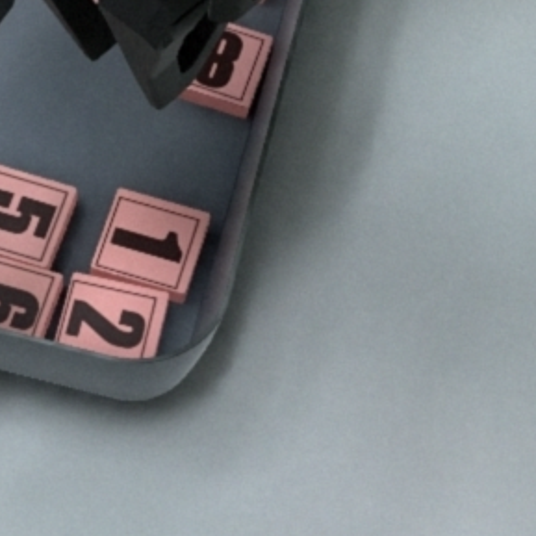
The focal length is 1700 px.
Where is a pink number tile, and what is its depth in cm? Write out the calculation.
Location: (136, 253)
Edges: (104, 229), (197, 259)
Size in pixels = sqrt((197 - 104)**2 + (259 - 229)**2) = 98 px
Real size ~ 3.0 cm
Depth = focal length * real size / size in pixels = 1700 * 3.0 / 98 = 52.0 cm
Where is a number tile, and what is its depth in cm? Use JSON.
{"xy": [17, 223], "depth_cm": 52.2}
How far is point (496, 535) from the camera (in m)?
0.495
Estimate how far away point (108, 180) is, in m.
0.538
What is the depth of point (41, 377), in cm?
50.4
